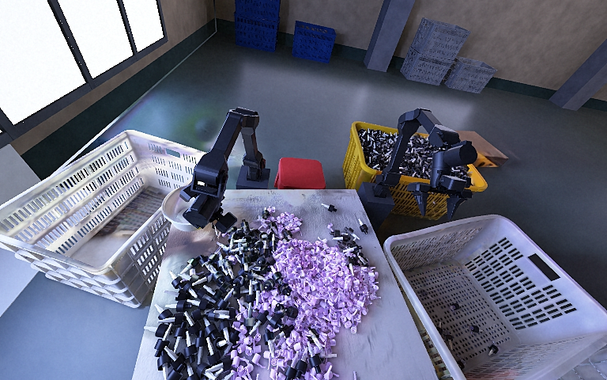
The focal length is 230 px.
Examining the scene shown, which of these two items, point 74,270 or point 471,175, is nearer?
point 74,270

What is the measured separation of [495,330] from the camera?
3.953ft

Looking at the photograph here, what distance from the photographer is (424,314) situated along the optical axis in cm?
79.5

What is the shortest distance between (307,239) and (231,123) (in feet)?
1.648

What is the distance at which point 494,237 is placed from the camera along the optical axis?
50.50 inches

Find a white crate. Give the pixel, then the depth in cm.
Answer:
[111,249], 113.5 cm

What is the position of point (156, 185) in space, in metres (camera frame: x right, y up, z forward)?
(-0.897, 0.027, 1.421)

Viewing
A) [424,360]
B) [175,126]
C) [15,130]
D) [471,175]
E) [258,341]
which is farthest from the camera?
[175,126]

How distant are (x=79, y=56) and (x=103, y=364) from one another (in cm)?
170.1

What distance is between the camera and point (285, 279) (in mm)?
710

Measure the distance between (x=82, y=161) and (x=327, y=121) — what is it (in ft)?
6.493

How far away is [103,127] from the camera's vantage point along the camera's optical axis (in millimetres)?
1735

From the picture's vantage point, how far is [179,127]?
1.919 m

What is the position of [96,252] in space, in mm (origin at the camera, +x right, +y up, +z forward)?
(-996, -298, 1115)

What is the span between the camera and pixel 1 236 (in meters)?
0.723

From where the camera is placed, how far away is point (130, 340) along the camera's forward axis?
0.917 m

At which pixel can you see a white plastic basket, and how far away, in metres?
(584, 328), 0.979 metres

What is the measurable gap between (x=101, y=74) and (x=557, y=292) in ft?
9.598

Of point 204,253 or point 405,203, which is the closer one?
point 204,253
